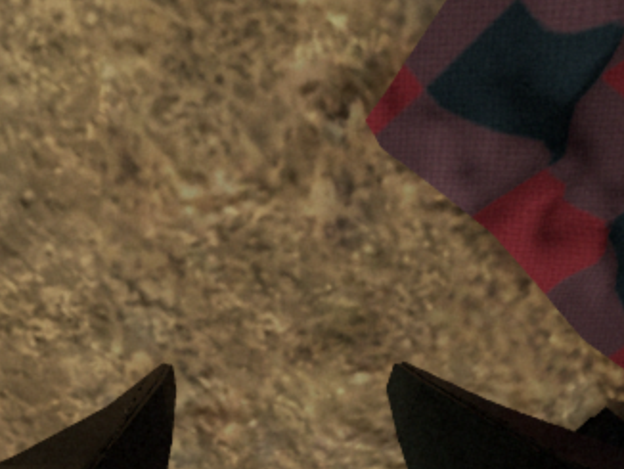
- Identify whichever of the spot at [460, 182] and the spot at [437, 466] lies farther from the camera.
- The spot at [460, 182]
- What's the distance to the spot at [439, 121] from the camera position?
- 26.0 cm
- dist the spot at [554, 177] to the spot at [439, 121]?
- 6.4 cm
- Tell me the distance between the camera and the spot at [600, 125].
- 27.4 cm
